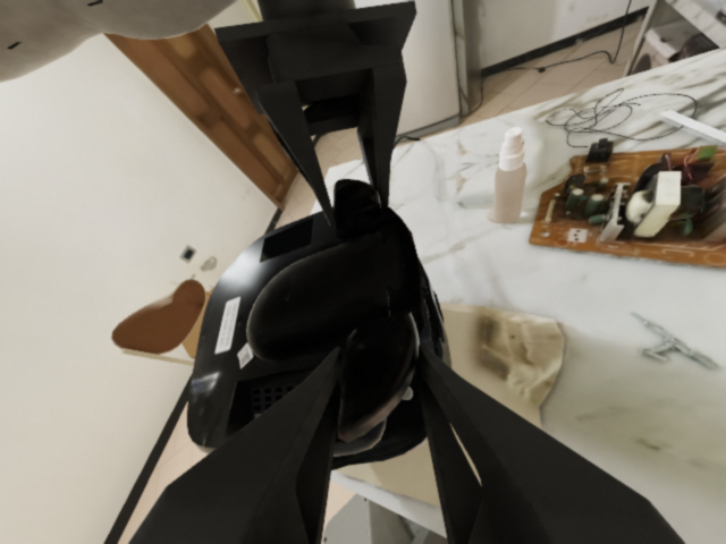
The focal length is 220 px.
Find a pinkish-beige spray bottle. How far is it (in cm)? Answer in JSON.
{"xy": [505, 197], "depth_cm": 27.6}
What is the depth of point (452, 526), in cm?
6.7
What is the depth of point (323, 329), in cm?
12.4
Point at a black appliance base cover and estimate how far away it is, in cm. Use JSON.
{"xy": [290, 268], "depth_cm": 16.4}
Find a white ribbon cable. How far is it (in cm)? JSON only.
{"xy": [719, 135], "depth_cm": 24.9}
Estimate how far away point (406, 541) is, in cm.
70.8
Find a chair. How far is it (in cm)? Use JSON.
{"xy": [167, 326], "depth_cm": 113.6}
